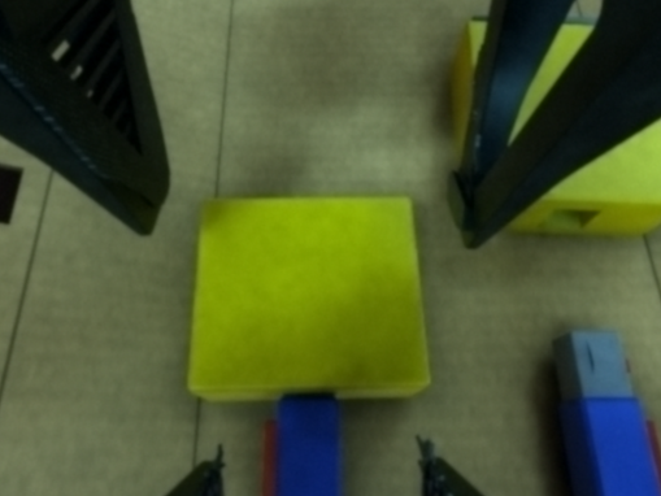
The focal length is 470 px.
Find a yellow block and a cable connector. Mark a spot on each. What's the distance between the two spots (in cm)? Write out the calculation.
Yellow block: at (330, 279), depth ≈ 12.9 cm
Cable connector: at (599, 443), depth ≈ 12.0 cm
Difference in the image plane ≈ 8.0 cm
Depth difference = 12.9 − 12.0 = 0.9 cm
Total distance = √(difference in the image plane² + depth difference²) = √(8.0² + 0.9²) = 8.1 cm
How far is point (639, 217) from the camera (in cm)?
14.8
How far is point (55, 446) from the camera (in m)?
0.121
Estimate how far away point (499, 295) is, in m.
0.154
